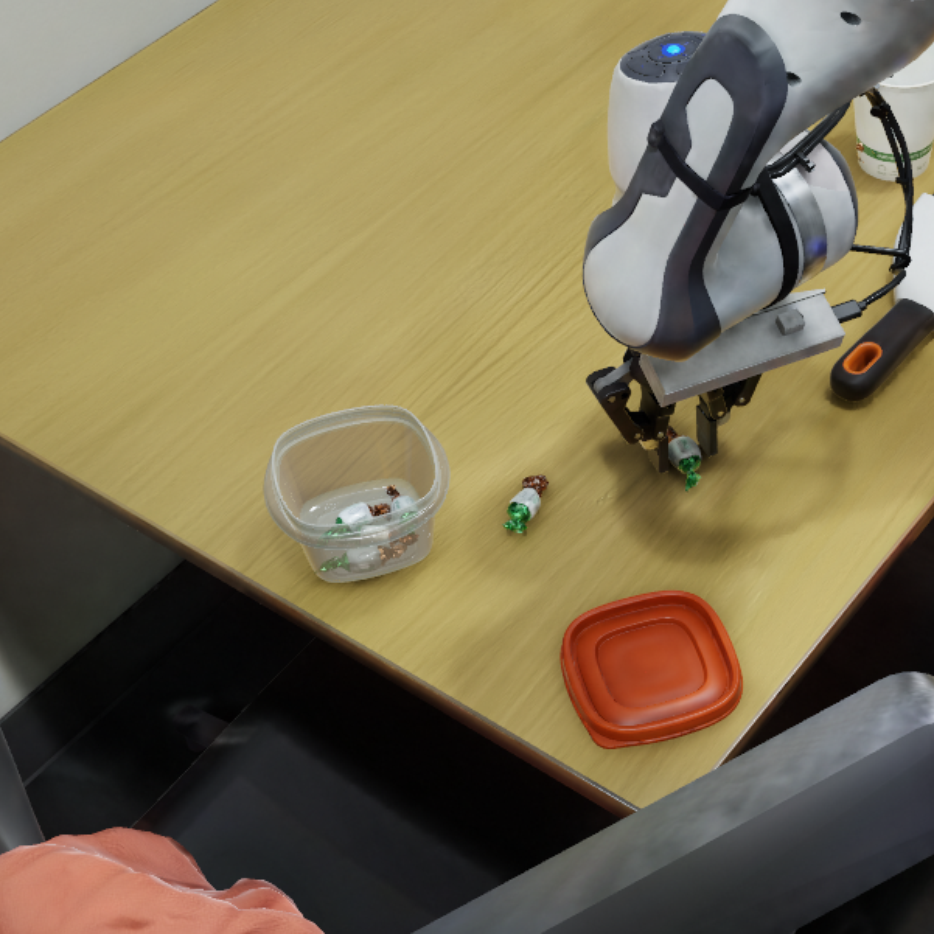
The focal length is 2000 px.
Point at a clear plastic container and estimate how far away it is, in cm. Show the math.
Location: (305, 493)
Endpoints: (270, 515), (448, 470)
Apparent size = sqrt((448 - 270)**2 + (515 - 470)**2) = 184 px
Actual size ~ 12.4 cm
Depth = focal length * actual size / apparent size = 2000 * 12.4 / 184 = 134.8 cm
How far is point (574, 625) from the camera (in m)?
1.346
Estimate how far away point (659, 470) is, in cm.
145.6
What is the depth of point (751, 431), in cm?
150.2
